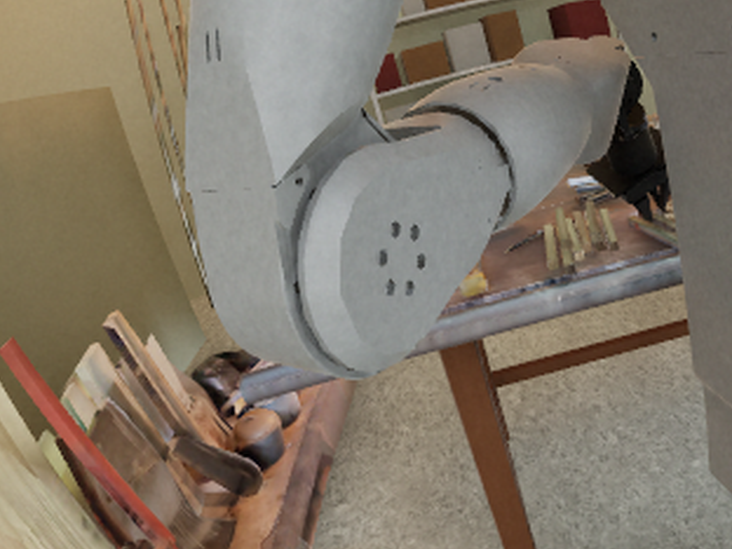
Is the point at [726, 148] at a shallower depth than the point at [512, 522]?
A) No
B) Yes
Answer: B
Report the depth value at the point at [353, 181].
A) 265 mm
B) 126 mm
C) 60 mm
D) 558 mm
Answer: A
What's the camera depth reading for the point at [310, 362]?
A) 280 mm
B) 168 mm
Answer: A
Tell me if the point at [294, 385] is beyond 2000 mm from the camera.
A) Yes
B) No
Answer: B
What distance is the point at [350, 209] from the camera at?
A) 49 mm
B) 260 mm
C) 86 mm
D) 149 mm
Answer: B
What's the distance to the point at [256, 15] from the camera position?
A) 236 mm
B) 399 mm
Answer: A
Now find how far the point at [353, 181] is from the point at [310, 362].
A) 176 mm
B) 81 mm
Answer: B
